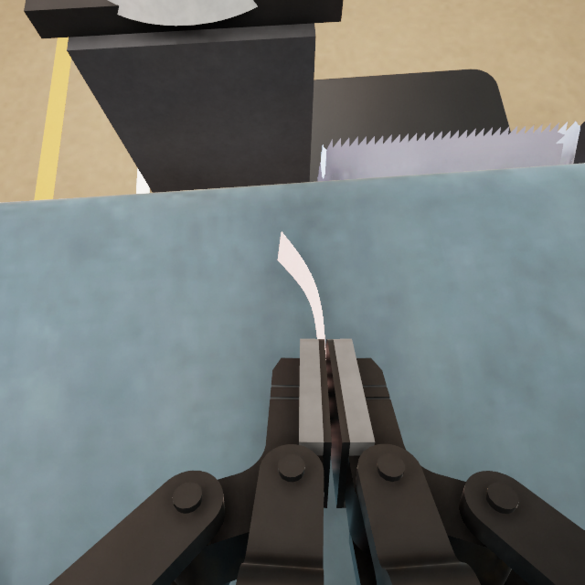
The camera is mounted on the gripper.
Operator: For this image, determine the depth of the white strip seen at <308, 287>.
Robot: 0.137 m
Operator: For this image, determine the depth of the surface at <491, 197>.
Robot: 0.207 m
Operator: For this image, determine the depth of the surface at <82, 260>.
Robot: 0.199 m
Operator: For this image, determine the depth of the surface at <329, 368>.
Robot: 0.111 m
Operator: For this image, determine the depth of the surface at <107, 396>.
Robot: 0.180 m
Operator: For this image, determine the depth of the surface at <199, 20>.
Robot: 0.229 m
